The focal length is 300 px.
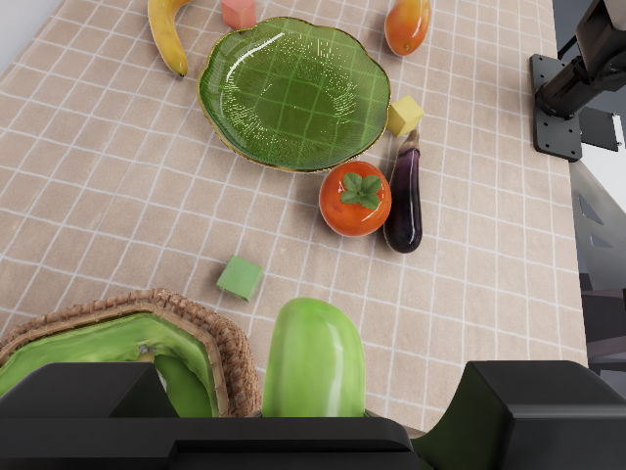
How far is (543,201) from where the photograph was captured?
41.2 centimetres

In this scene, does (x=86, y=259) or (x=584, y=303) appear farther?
(x=584, y=303)

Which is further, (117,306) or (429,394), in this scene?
(429,394)

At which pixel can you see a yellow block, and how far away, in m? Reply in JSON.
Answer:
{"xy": [409, 115], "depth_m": 0.394}

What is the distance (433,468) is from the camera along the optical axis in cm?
6.2

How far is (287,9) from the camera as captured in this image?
484mm

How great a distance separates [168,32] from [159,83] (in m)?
0.066

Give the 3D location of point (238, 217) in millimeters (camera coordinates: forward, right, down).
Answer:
(354, -89, -20)

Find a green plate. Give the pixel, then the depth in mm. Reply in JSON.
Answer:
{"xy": [300, 123], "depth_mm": 404}

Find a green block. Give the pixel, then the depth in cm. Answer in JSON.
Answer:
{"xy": [235, 274], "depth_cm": 30.0}

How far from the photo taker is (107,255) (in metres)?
0.324

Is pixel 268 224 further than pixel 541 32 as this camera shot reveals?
No

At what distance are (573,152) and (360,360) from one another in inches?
19.99

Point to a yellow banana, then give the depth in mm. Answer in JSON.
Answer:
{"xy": [167, 10], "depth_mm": 414}

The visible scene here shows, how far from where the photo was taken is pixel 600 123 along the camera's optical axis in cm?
48.3

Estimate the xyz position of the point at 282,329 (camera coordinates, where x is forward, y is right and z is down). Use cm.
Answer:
(13.4, -1.4, 4.2)

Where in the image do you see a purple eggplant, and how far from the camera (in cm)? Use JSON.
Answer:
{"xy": [407, 191], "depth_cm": 34.8}

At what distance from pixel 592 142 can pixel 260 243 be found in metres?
0.535

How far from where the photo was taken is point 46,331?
0.597 feet

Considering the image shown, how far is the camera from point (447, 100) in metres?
0.455

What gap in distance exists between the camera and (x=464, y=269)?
14.40 inches

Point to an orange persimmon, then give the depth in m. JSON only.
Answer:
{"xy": [361, 184], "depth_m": 0.326}

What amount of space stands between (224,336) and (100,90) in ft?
1.282
